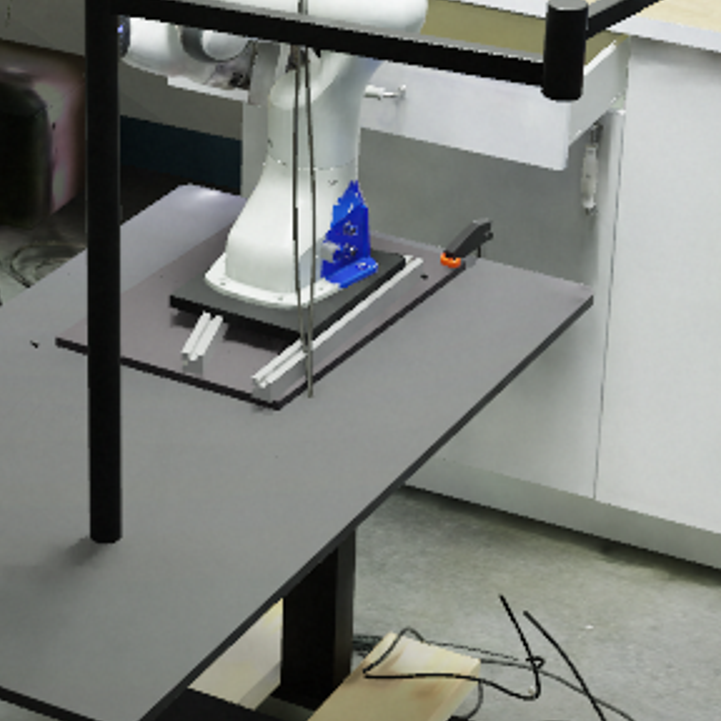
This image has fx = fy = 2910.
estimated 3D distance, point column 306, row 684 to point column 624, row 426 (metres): 0.68
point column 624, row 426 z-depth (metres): 4.31
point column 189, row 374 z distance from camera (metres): 3.35
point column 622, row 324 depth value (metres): 4.24
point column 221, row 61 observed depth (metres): 3.71
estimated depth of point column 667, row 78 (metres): 4.04
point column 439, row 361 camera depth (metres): 3.43
